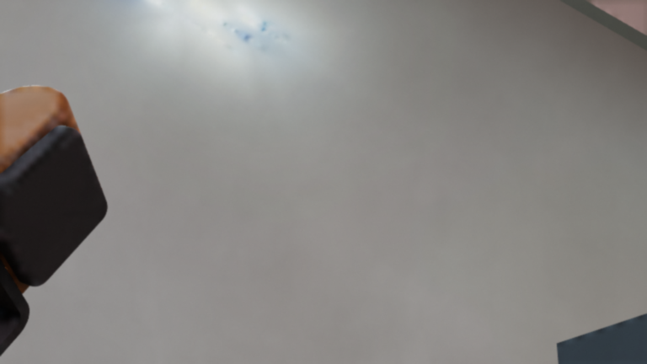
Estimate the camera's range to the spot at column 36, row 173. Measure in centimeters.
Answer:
9.4 cm
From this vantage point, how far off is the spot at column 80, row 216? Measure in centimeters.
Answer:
10.7 cm
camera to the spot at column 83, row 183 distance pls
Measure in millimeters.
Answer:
105 mm
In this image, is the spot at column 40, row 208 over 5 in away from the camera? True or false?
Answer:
false
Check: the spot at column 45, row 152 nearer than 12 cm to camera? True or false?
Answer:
true
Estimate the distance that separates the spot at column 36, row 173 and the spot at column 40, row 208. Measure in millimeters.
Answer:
6 mm
